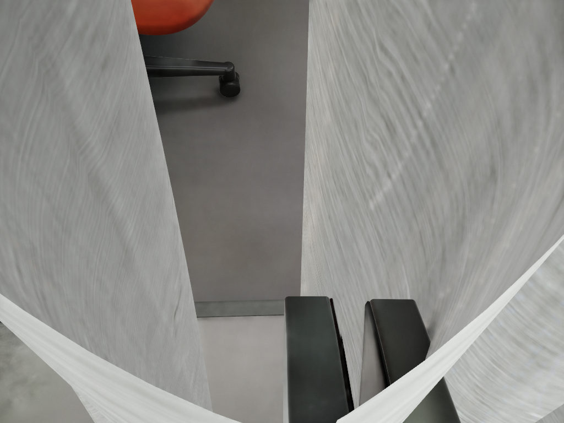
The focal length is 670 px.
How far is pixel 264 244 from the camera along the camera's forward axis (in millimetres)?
1556

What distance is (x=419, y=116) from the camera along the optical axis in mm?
97

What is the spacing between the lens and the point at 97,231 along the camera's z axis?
0.323 ft

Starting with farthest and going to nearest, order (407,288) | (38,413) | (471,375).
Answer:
(38,413) → (471,375) → (407,288)

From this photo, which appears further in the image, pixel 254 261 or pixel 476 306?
pixel 254 261

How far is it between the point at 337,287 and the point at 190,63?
1554 millimetres

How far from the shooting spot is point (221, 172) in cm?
165.4

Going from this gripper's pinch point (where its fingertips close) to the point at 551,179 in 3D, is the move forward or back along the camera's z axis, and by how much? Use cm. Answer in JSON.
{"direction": "back", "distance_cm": 5.3}

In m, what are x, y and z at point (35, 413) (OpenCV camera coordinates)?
(-0.506, 0.415, 1.367)

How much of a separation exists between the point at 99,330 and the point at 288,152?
5.234 feet

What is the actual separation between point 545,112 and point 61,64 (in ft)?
0.173

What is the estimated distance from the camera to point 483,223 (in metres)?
0.072

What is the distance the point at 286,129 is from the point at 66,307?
1657 millimetres

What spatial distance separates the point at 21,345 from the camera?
1.439 metres

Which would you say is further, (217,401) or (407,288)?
(217,401)

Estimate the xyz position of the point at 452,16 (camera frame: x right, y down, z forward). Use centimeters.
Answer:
(2.0, -2.3, 7.9)

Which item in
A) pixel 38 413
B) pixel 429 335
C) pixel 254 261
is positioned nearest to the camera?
pixel 429 335

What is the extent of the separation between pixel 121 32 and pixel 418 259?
58 millimetres

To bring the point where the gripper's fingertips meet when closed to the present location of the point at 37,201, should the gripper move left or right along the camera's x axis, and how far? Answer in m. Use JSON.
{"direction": "left", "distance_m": 0.037}

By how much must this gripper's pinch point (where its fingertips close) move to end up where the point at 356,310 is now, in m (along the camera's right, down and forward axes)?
(0.010, 0.004, 0.076)

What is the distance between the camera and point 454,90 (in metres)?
0.083

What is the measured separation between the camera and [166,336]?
6.30 inches

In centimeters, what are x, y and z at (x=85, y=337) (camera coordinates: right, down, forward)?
(-2.5, 1.6, 8.3)

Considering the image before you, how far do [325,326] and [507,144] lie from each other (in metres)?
0.033

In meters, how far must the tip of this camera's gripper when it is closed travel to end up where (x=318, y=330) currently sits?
0.015

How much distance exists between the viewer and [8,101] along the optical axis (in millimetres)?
65

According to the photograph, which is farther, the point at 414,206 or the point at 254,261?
the point at 254,261
